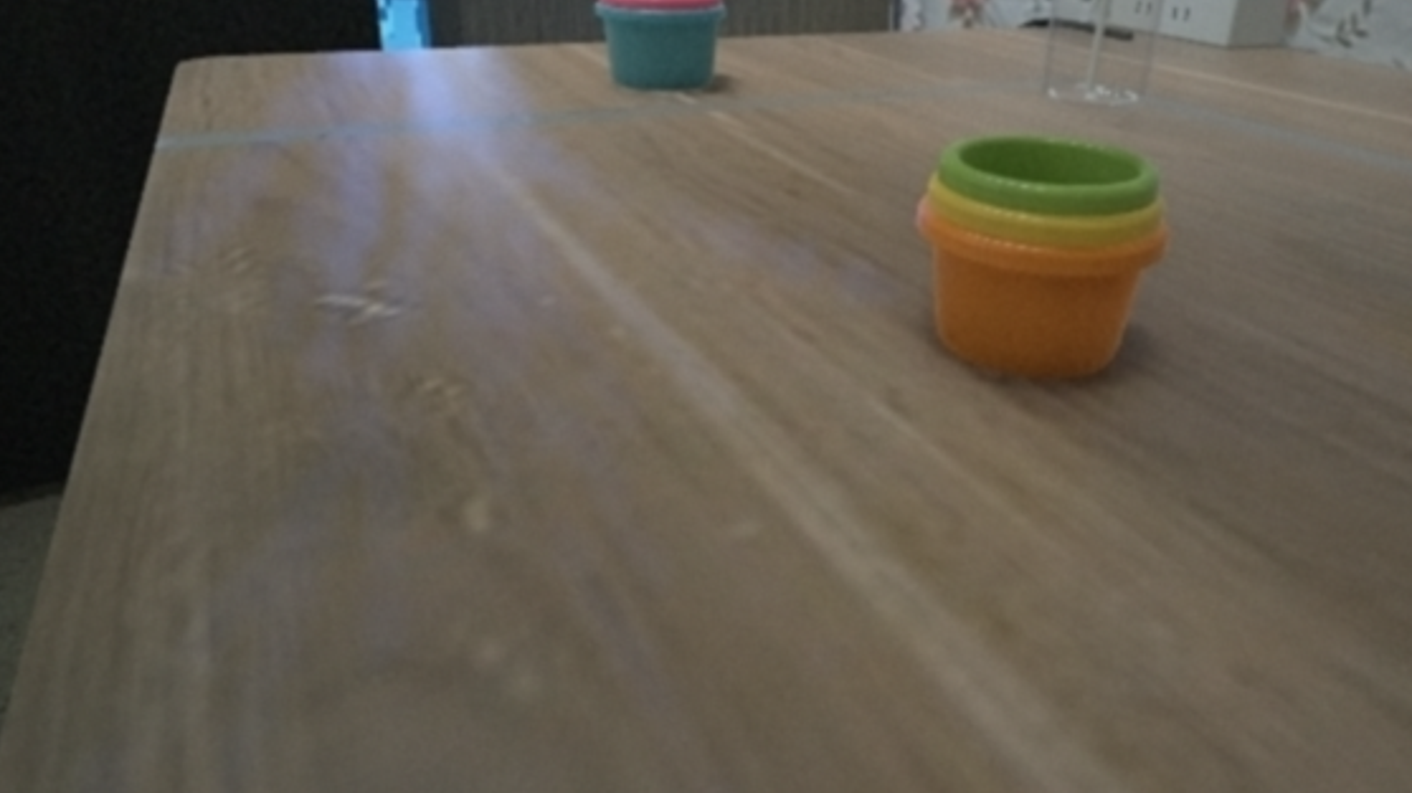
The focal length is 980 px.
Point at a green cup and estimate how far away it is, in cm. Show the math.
Pixel: (1000, 183)
Endpoints: (938, 166), (1160, 185)
Size in the image = sqrt((1160 - 938)**2 + (185 - 166)**2) = 223 px
Real size ~ 4.7 cm
Depth = focal length * real size / size in the image = 980 * 4.7 / 223 = 20.7 cm
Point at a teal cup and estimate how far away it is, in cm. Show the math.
Pixel: (680, 62)
Endpoints: (606, 46), (714, 48)
Size in the image = sqrt((714 - 606)**2 + (48 - 46)**2) = 108 px
Real size ~ 5.5 cm
Depth = focal length * real size / size in the image = 980 * 5.5 / 108 = 49.9 cm
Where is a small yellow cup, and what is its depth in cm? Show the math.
Pixel: (956, 214)
Endpoints: (927, 201), (1163, 225)
Size in the image = sqrt((1163 - 927)**2 + (225 - 201)**2) = 237 px
Real size ~ 5.0 cm
Depth = focal length * real size / size in the image = 980 * 5.0 / 237 = 20.7 cm
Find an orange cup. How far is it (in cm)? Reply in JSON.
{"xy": [1053, 305], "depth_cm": 20.7}
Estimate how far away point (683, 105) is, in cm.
46.8
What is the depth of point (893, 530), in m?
0.163
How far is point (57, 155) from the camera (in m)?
1.496
